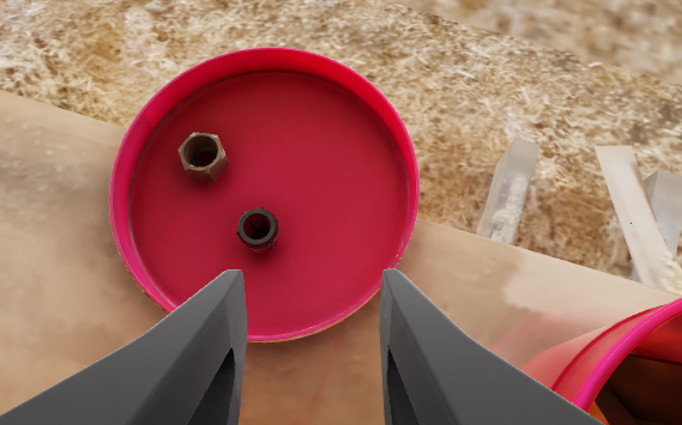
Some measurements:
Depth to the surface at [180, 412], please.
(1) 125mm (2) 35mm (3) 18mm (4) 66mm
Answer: 4
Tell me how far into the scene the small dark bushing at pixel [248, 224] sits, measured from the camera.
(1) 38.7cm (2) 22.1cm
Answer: 2
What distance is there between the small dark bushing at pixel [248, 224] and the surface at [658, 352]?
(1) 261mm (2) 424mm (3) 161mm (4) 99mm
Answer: 3
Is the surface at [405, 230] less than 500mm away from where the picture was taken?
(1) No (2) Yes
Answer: 2
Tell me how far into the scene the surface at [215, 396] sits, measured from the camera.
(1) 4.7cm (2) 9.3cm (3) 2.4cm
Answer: 2
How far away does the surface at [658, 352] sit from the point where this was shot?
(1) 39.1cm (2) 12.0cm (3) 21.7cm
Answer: 3
